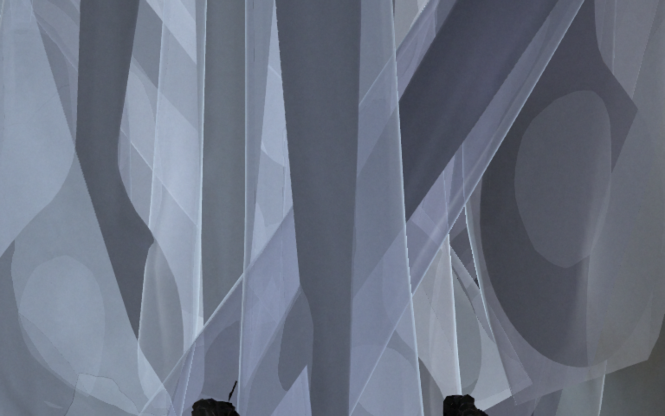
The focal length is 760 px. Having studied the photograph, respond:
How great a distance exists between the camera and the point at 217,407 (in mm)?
84

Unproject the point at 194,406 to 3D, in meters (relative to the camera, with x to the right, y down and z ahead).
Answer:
(-0.015, 0.021, 0.081)

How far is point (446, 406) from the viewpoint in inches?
3.51

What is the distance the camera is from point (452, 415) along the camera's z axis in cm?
8.6

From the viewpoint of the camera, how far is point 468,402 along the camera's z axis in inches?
3.30

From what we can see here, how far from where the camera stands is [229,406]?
89 mm

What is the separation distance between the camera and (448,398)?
8.9 centimetres

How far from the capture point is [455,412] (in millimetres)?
85

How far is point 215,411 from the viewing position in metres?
0.083

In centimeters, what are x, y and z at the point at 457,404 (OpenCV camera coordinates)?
(1.4, 2.2, 8.5)

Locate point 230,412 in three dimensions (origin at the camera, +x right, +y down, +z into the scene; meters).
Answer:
(-0.012, 0.024, 0.088)

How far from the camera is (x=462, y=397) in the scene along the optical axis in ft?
0.279
